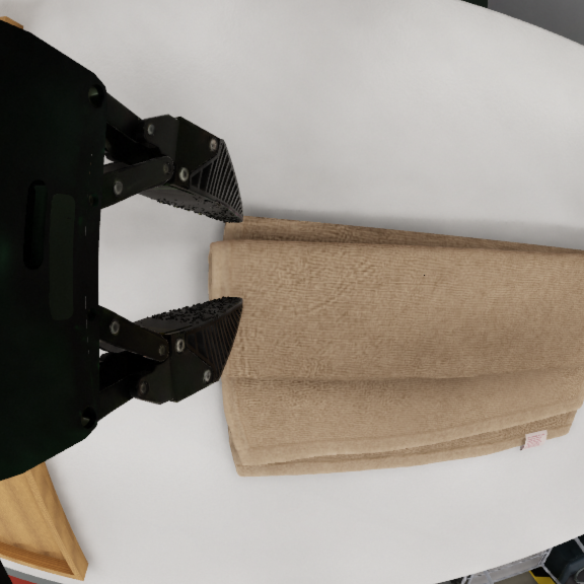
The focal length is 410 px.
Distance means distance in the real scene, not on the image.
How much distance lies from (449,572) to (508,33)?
561 millimetres

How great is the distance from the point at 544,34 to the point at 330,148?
7.75 inches

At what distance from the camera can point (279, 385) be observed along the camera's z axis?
0.919 feet

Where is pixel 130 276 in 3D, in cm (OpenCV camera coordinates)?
(-10.9, -0.8, 26.0)

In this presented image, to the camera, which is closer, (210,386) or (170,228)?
(170,228)

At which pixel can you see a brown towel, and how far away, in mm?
[399, 322], 255 mm

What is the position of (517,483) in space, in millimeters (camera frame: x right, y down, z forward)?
(223, 210, 348)

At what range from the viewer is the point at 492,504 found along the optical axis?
35.4cm

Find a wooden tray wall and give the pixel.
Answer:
(77, 570)

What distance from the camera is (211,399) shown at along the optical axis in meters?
0.29

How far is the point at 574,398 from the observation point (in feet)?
1.03

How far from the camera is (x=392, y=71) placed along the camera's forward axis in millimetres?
230

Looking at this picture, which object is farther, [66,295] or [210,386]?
[210,386]

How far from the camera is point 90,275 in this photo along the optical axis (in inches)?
3.23

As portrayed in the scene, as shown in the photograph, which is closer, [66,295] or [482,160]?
[66,295]

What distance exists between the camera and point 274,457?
0.976 ft

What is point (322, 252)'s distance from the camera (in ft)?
0.78

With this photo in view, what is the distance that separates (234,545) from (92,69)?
0.40 m

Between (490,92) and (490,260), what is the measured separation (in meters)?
0.12
